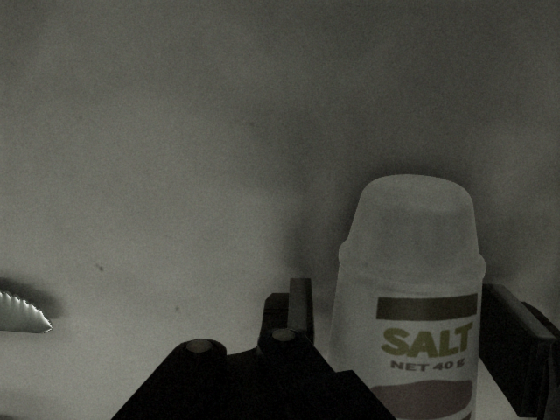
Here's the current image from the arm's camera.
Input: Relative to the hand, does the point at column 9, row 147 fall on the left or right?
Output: left
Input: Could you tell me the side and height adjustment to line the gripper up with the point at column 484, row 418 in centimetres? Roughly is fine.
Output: right: 4 cm, down: 5 cm
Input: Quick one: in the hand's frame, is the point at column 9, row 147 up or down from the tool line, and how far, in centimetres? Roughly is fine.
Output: up: 5 cm
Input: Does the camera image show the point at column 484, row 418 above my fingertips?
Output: no
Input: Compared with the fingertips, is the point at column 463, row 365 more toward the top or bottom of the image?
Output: bottom
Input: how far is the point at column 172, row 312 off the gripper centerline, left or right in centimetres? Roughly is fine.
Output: left: 7 cm
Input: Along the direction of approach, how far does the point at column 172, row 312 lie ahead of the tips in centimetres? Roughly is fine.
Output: roughly 1 cm
